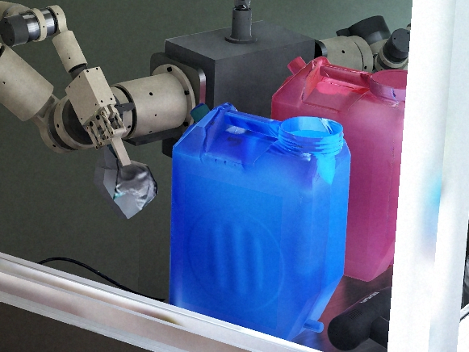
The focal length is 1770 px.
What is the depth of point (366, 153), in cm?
351.3
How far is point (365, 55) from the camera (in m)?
4.072
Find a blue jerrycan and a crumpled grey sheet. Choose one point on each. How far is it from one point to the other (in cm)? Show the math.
Blue jerrycan: at (249, 249), depth ≈ 327.3 cm
Crumpled grey sheet: at (130, 196), depth ≈ 336.8 cm
Offset in the image plane ≈ 24.7 cm
Depth offset = 336.8 - 327.3 = 9.5 cm
Total distance = √(offset in the image plane² + depth offset²) = √(24.7² + 9.5²) = 26.5 cm
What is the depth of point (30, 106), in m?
3.624
